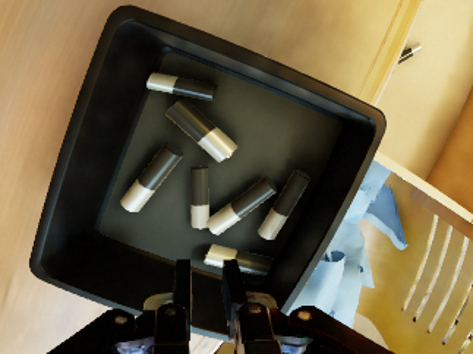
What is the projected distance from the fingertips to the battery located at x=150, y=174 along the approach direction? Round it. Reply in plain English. To be level with the battery located at x=150, y=174, the gripper must still advance 6 cm.
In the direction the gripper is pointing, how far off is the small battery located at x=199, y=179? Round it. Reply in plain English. Moving straight along its axis, the tool tip reaches the level of the small battery located at x=199, y=179 after 7 cm.
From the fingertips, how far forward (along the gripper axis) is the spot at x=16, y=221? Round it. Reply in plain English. Looking down the gripper's axis, the fingertips are behind the spot at x=16, y=221 by 8 cm.
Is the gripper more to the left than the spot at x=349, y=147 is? yes
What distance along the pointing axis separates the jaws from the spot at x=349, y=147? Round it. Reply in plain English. The fingertips would draw level with the spot at x=349, y=147 after a forward move of 6 cm.
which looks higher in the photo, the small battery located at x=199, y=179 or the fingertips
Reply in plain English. The small battery located at x=199, y=179 is higher in the photo.
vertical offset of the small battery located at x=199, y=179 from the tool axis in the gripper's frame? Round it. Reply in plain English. The gripper's vertical error to the small battery located at x=199, y=179, expressed in its own frame, is 3 cm up.
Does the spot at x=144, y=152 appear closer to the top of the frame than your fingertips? Yes.
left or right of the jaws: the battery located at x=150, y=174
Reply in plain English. To line up with the battery located at x=150, y=174, the gripper must shift left.
